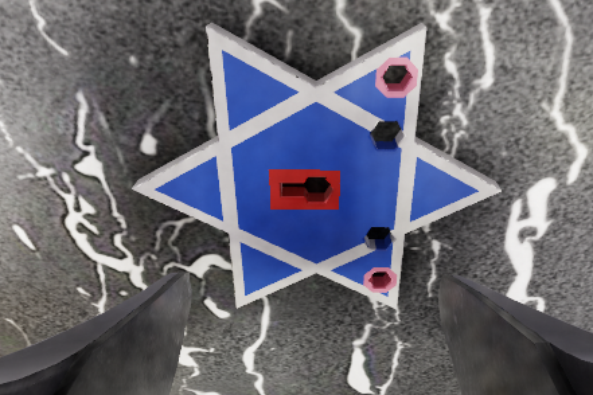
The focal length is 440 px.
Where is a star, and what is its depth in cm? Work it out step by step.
Position in the image: (258, 137)
Edge pixels: (162, 165), (467, 165)
Span in pixels = 467 - 162 = 305 px
Actual span ≈ 9.0 cm
Depth = focal length × actual span / span in pixels = 440 × 9.0 / 305 = 13.0 cm
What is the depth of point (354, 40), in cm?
12.0
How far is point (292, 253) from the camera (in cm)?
14.3
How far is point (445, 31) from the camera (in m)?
0.12
